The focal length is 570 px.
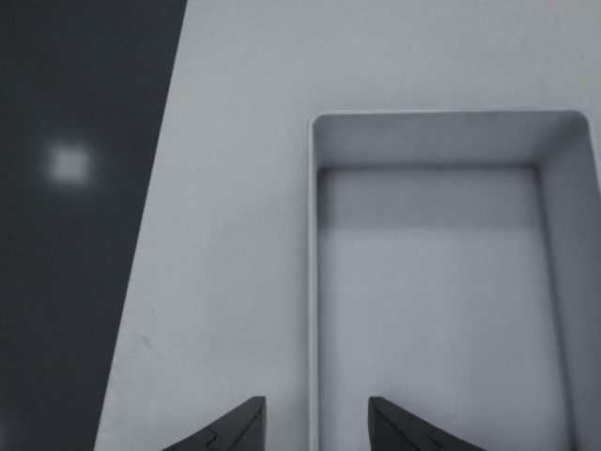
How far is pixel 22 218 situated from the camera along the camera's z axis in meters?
1.058

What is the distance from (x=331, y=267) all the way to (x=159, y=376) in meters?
0.087

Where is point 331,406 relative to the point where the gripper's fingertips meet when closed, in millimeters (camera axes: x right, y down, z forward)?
(8, 18, 57)

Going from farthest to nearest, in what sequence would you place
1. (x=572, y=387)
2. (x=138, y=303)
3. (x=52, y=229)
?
1. (x=52, y=229)
2. (x=138, y=303)
3. (x=572, y=387)

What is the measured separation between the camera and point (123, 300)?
3.297 ft

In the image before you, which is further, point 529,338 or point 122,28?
point 122,28

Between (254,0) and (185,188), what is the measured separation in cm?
10.9

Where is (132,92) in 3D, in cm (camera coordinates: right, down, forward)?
(-33.4, -26.5, 112.9)

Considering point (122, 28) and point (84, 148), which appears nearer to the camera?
point (84, 148)

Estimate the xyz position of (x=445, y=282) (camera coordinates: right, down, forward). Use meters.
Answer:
(0.063, 0.025, 0.245)

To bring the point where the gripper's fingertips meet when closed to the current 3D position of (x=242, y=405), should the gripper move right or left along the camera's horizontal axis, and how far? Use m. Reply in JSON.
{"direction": "left", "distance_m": 0.022}

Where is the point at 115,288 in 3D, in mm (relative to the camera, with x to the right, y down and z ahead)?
(-330, 113, 1011)

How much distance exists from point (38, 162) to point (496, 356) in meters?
1.052

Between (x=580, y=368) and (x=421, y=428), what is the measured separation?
112 mm

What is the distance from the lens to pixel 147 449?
23.3 cm

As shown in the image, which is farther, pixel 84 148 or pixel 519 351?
pixel 84 148

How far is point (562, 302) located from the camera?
232mm

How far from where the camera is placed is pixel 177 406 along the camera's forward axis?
0.778 ft

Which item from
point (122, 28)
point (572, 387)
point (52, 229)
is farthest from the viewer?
point (122, 28)

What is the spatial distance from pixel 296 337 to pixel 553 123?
0.446 ft

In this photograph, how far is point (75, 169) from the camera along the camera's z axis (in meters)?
1.084

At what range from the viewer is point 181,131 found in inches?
10.83

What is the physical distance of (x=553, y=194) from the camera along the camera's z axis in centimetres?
24.1

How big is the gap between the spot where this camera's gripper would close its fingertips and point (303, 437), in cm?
6.5

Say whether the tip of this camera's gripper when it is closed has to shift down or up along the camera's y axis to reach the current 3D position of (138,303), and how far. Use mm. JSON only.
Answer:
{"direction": "up", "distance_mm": 22}

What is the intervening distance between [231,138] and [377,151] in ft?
0.239

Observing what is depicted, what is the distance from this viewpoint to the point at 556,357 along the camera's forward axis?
23.4cm
